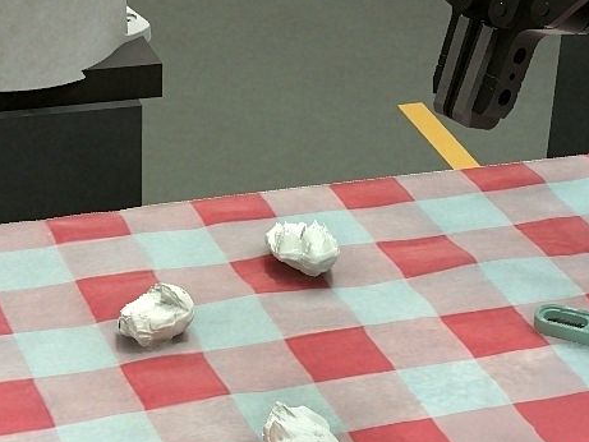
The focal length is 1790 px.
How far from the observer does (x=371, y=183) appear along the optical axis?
101.1cm

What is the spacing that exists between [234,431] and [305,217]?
0.213 m

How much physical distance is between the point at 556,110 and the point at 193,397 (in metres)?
0.633

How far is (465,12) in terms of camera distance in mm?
657

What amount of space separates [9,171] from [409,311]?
31.8cm

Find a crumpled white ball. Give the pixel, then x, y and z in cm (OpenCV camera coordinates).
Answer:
(308, 433), at (0.6, 8.9, 74.9)

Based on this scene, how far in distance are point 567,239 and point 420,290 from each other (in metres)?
0.101

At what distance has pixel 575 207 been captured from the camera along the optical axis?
3.263ft

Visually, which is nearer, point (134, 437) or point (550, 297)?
point (134, 437)

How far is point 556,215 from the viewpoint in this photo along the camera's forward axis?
0.983 m

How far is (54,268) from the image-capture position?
0.907 meters

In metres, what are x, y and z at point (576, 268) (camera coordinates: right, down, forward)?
(0.147, 0.025, 0.931)

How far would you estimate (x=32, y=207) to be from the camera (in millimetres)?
1104

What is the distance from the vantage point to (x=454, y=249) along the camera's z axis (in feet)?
3.083

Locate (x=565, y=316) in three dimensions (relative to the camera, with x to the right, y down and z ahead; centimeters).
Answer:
(13.3, 4.7, 87.8)

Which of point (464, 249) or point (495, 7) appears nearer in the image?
point (495, 7)

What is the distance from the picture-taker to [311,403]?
0.808 metres

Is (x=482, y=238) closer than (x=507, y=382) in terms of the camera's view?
No
